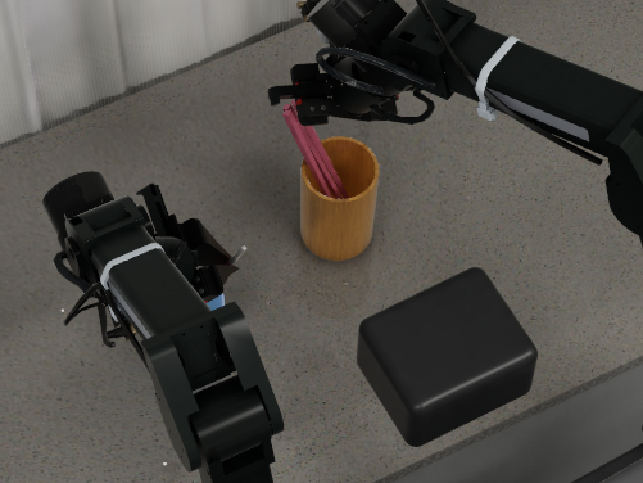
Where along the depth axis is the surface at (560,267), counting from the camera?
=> 2.61 meters.
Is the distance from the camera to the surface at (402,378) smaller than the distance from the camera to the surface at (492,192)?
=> Yes.
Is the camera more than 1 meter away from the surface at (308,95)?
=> Yes.
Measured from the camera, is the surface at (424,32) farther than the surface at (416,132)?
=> No.
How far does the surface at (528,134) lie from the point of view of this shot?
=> 2.70 meters.
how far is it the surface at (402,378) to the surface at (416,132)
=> 0.67 meters.
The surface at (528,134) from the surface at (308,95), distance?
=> 0.48 meters.
